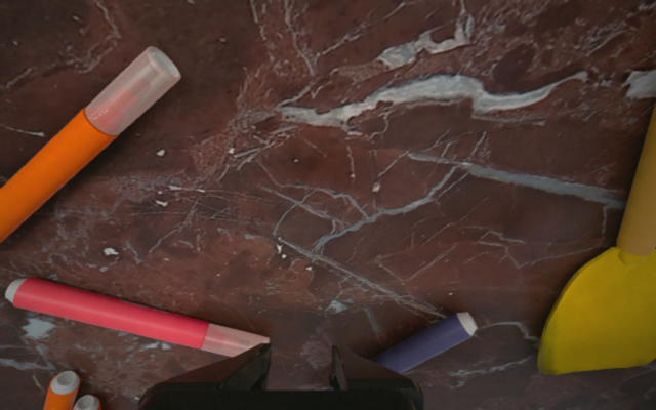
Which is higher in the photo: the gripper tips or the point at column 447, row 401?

the gripper tips

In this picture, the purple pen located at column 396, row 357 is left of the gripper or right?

right

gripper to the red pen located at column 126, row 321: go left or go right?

left

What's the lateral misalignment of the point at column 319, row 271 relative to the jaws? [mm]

7 mm right

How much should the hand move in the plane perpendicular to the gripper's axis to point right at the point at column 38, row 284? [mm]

135 mm left, 31 mm up

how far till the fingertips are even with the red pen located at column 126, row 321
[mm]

17 mm

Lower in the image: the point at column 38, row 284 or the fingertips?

the fingertips

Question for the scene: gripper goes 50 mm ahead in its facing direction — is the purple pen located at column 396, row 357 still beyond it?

no

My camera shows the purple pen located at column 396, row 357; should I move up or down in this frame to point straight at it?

down

